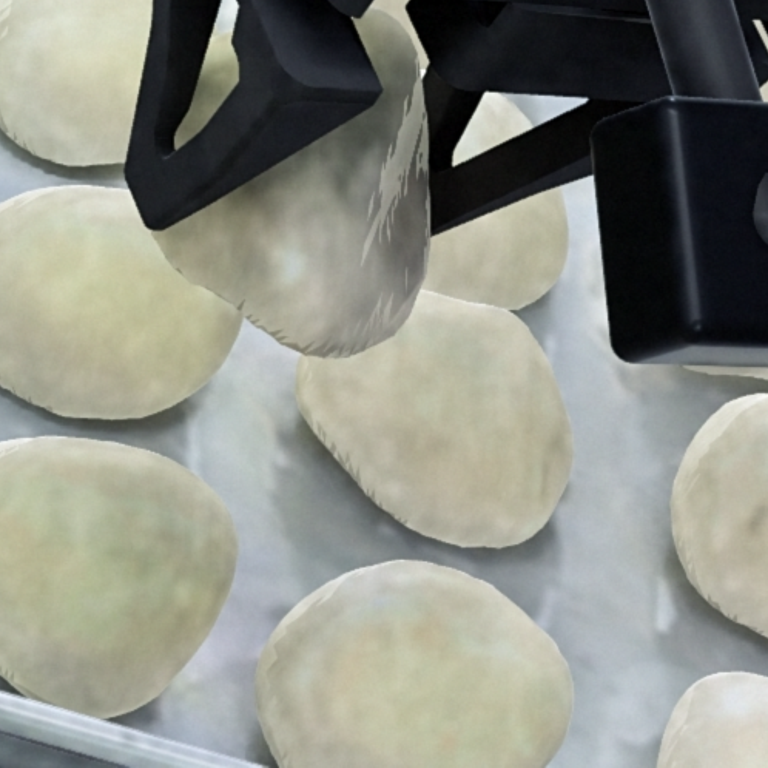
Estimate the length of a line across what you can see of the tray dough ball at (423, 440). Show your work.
Physical size: about 5.2 cm
Endpoints: (353, 478), (553, 372)
Size in the image = sqrt((553 - 353)^2 + (478 - 372)^2) = 226 px
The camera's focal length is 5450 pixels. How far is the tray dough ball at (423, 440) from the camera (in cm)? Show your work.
Depth = focal length * physical size / size in the image = 5450 * 5.2 / 226 = 125.4 cm
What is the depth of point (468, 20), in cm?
93.9
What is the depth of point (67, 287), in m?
1.23
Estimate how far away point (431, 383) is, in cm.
123.7
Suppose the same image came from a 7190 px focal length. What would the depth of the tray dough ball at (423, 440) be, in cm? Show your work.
Depth = focal length * physical size / size in the image = 7190 * 5.2 / 226 = 165.4 cm
